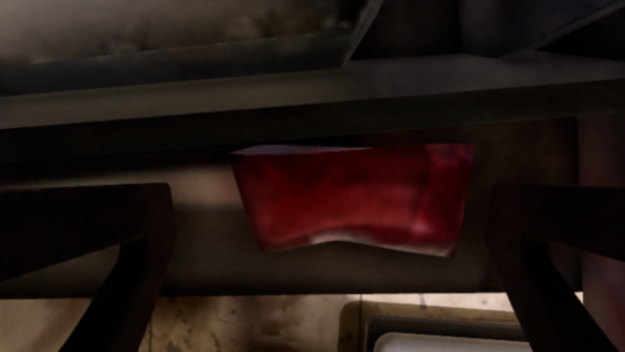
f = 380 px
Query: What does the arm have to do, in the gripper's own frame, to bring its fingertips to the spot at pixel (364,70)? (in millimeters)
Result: The hand-frame displacement from the fingertips to the spot at pixel (364,70) is 7 mm right, 31 mm up and 5 mm forward.
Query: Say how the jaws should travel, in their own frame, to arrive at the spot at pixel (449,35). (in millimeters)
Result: In gripper coordinates, the offset from the fingertips to the spot at pixel (449,35) is 32 mm right, 37 mm up and 29 mm forward.
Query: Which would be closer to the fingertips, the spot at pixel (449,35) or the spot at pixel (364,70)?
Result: Of the spot at pixel (449,35) and the spot at pixel (364,70), the one the claw is nearest to is the spot at pixel (364,70).
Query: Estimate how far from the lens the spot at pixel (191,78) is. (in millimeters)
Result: The estimated depth of the spot at pixel (191,78) from the camera is 88 mm.
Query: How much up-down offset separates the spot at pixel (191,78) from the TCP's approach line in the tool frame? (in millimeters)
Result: Looking through the wrist camera, the vertical separation between the gripper's forward line and the spot at pixel (191,78) is 28 mm up.
